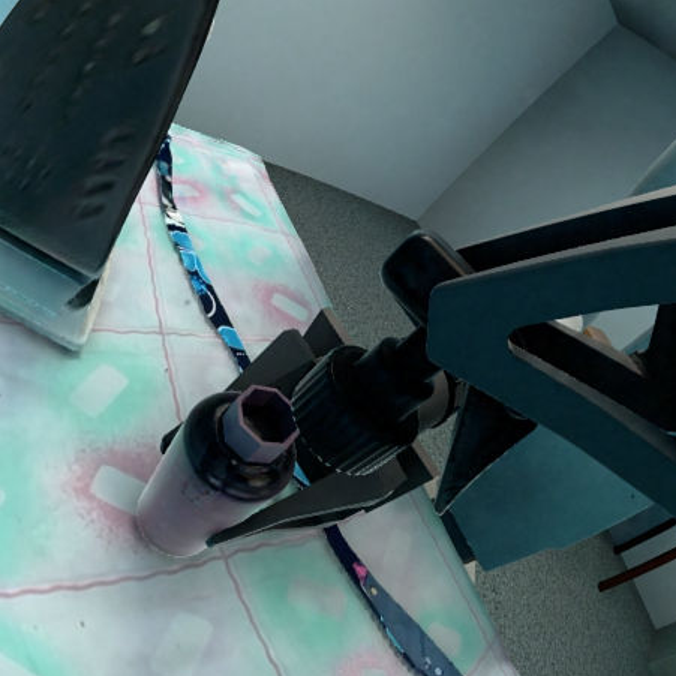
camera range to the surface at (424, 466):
18.4 centimeters.
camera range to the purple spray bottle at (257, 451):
12.3 centimeters.
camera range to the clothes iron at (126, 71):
13.9 centimeters.
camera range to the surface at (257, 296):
36.0 centimeters.
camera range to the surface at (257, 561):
20.8 centimeters.
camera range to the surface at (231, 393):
14.6 centimeters.
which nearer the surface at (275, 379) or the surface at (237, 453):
The surface at (237, 453).
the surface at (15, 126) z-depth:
13.7 centimeters.
